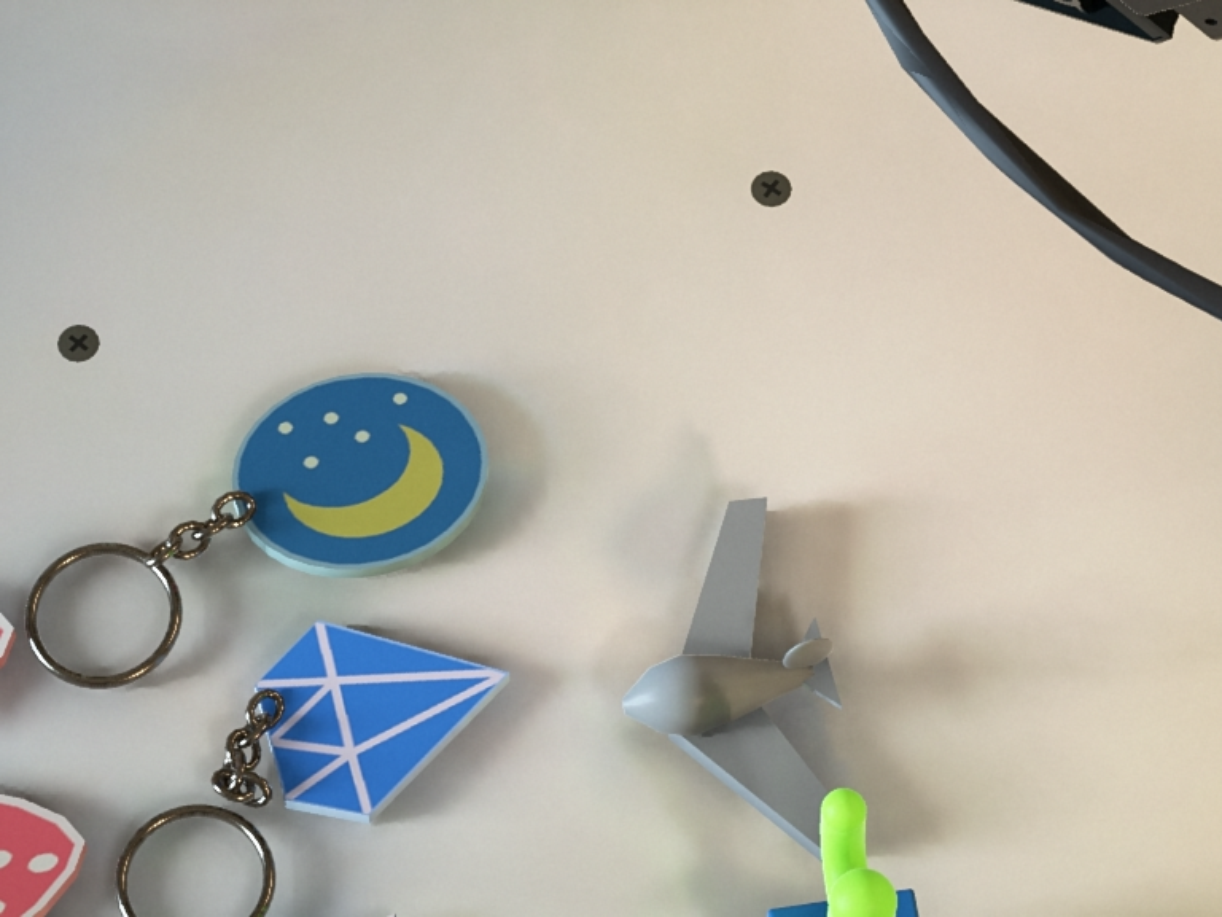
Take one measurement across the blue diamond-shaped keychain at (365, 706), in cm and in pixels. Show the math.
True span: about 3.6 cm
Opposite edges: (335, 817), (384, 638)
Apparent span = sqrt((384 - 335)^2 + (817 - 638)^2) = 186 px
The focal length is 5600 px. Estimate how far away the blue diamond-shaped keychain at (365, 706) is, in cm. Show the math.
Distance from the camera = focal length * true span / apparent span = 5600 * 3.6 / 186 = 108.4 cm
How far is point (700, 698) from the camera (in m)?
1.036
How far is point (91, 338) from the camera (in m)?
1.080
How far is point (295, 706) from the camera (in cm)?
104.4
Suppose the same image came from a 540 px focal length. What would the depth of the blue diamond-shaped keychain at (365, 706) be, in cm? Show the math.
Distance from the camera = focal length * true span / apparent span = 540 * 3.6 / 186 = 10.5 cm
